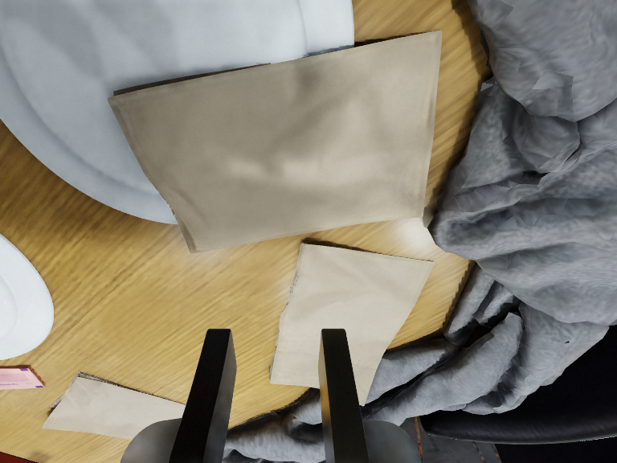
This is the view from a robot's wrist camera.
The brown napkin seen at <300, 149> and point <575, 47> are 4.7 inches apart.
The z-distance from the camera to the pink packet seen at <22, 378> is 10.8 inches.
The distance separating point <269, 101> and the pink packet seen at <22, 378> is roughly 13.4 inches.
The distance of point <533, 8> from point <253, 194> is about 5.8 inches.
